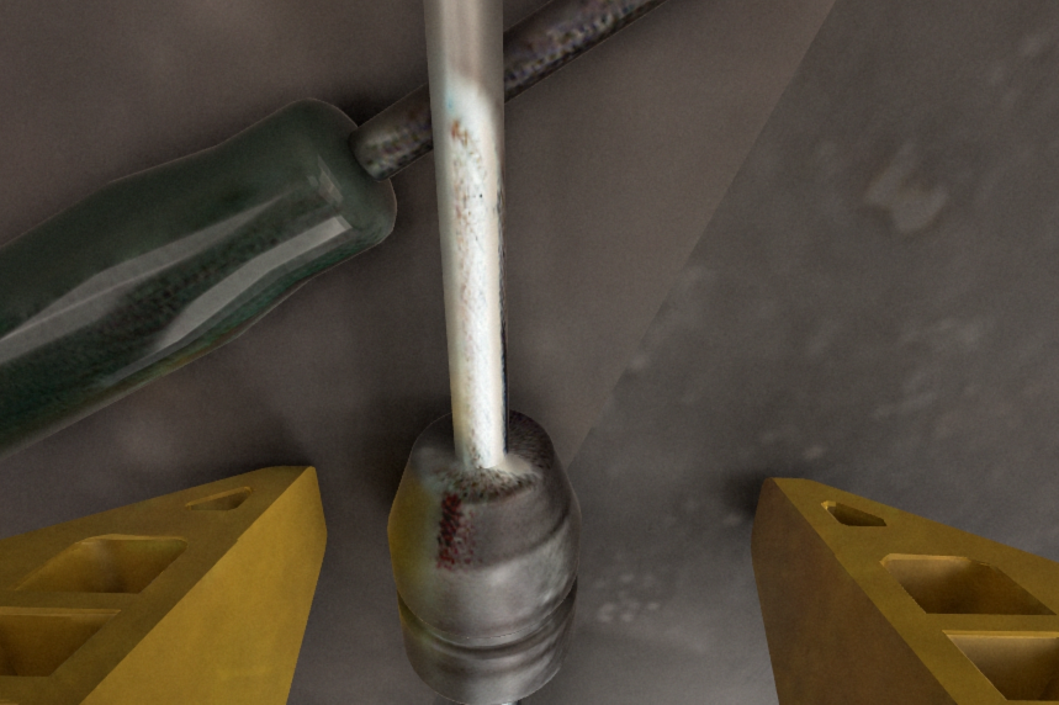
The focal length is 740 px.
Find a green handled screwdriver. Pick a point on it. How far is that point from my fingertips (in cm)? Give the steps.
Where the fingertips would meet: pixel (537, 501), depth ≈ 9.7 cm
Green handled screwdriver: pixel (149, 237), depth ≈ 6.0 cm
Ahead = object depth - fingertip depth = 6.0 - 9.7 = -3.7 cm
Right of the fingertips ≈ -3.0 cm
Down from the fingertips ≈ -3.1 cm
Distance = sqrt(ahead^2 + right^2 + down^2) = sqrt((-3.7)^2 + (-3.0)^2 + (-3.1)^2) = 5.7 cm
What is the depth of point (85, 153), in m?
0.072
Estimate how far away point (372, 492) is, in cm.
9.7
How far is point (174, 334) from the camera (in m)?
0.064
